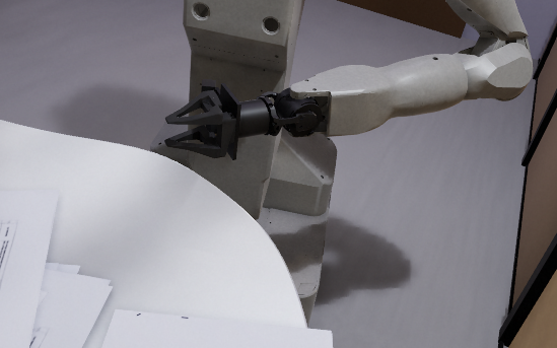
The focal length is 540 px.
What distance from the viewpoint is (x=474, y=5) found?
0.927 m

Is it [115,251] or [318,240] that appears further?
[318,240]

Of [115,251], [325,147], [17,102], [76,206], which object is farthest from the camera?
[17,102]

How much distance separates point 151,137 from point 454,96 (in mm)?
1336

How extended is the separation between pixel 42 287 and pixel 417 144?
188.5cm

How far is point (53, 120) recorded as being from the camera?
2.034 m

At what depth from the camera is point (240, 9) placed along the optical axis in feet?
2.928

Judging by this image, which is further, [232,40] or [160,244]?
[232,40]

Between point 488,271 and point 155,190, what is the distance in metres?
1.330

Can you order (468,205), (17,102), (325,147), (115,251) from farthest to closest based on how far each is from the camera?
1. (17,102)
2. (468,205)
3. (325,147)
4. (115,251)

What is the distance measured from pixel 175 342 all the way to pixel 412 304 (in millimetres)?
1159

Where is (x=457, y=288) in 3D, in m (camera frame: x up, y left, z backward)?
(-0.348, -0.543, -1.628)

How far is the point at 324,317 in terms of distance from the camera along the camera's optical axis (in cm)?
148.7

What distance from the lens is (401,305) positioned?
1550 mm

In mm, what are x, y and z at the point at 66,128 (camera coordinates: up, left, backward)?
(167, 766, -2006)

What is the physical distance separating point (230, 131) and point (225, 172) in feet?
1.212

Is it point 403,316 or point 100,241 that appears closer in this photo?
point 100,241

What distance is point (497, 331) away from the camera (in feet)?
4.987

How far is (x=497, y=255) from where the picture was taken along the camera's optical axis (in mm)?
1768

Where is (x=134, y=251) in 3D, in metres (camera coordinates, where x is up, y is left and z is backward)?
(-0.085, 0.160, -0.619)

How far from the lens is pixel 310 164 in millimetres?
1374

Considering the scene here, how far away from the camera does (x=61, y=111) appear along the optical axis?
2.087 metres

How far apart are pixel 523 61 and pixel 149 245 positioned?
0.749 metres
